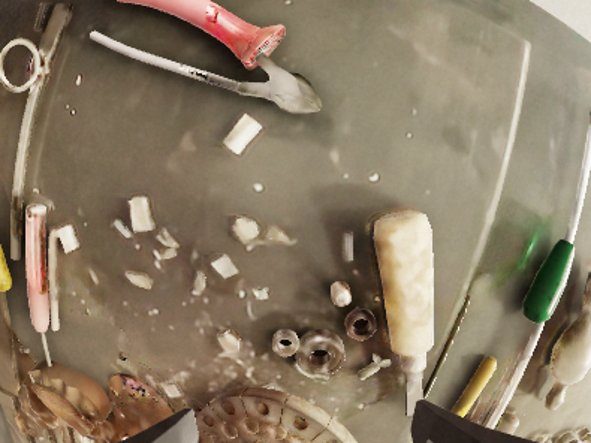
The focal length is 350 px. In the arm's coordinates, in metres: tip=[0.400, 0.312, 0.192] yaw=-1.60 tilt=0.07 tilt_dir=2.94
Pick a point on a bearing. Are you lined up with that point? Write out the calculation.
Bearing: at (308, 343)
Going straight down, the gripper lands at: (304, 297)
Offset right in the picture ≈ 0.003 m
Offset up in the picture ≈ -0.026 m
Picture right, in the arm's axes = (cos(yaw), sin(yaw)) = (cos(-1.60), sin(-1.60)) = (-0.029, -1.000)
Picture up, in the arm's axes = (-sin(yaw), cos(yaw)) = (1.000, -0.029)
Move = offset right × picture right + offset up × picture up = 0.003 × (-0.029, -1.000) + (-0.026) × (1.000, -0.029) = (-0.026, -0.002) m
Goal = tip + move = (0.400, 0.312) + (-0.026, -0.002) = (0.374, 0.310) m
Length of the move = √((-0.026)² + (-0.002)²) = 0.026 m
Lined up (within 0.02 m)? 0.026 ≥ 0.02, so no
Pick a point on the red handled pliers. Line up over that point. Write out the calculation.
Red handled pliers: at (279, 87)
Going straight down, the gripper lands at: (304, 297)
Offset right in the picture ≈ -0.012 m
Offset up in the picture ≈ 0.119 m
Picture right, in the arm's axes = (cos(yaw), sin(yaw)) = (cos(-1.60), sin(-1.60)) = (-0.029, -1.000)
Picture up, in the arm's axes = (-sin(yaw), cos(yaw)) = (1.000, -0.029)
Move = offset right × picture right + offset up × picture up = -0.012 × (-0.029, -1.000) + 0.119 × (1.000, -0.029) = (0.119, 0.009) m
Goal = tip + move = (0.400, 0.312) + (0.119, 0.009) = (0.519, 0.321) m
Length of the move = √(0.119² + 0.009²) = 0.119 m
Lined up before moving (within 0.02 m)? 0.119 ≥ 0.02, so no
